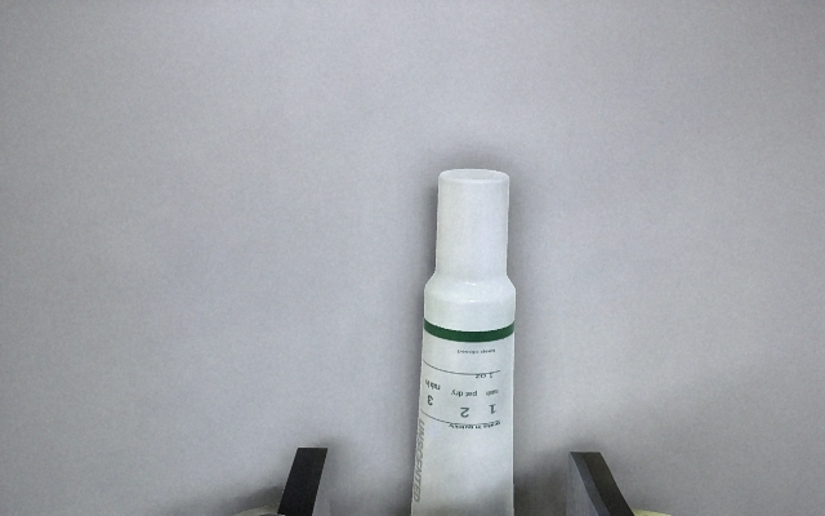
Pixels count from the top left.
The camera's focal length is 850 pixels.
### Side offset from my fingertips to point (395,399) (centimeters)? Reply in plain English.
Should be 1.3 centimetres left.

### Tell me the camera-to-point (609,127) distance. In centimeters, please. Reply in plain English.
That's 21.0 centimetres.

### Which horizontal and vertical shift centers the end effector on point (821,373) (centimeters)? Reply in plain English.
9.8 centimetres right and 2.2 centimetres up, roughly.

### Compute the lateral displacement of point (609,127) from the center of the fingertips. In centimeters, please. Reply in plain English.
Looks like 3.9 centimetres right.

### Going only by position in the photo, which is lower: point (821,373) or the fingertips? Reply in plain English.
In the photo, the fingertips appear lower than point (821,373).

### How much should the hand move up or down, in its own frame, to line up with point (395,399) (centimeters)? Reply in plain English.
Shift 1.5 centimetres up to line up.

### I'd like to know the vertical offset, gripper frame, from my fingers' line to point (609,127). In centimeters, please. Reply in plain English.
Roughly 8.6 centimetres up.

